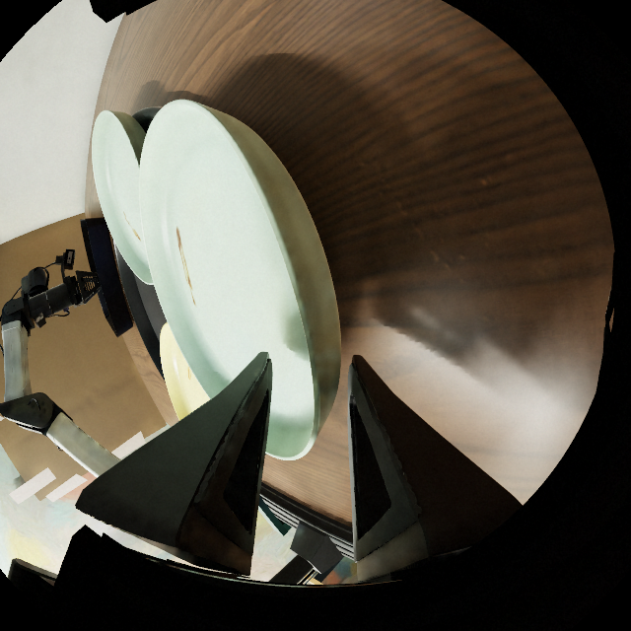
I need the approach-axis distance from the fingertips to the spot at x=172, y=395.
about 137 mm
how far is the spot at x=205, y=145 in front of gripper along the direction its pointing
about 51 mm
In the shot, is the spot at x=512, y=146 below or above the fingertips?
above
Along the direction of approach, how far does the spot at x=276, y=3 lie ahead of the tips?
about 72 mm
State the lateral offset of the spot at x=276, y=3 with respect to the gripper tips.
left 18 mm
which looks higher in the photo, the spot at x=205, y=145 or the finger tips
the spot at x=205, y=145
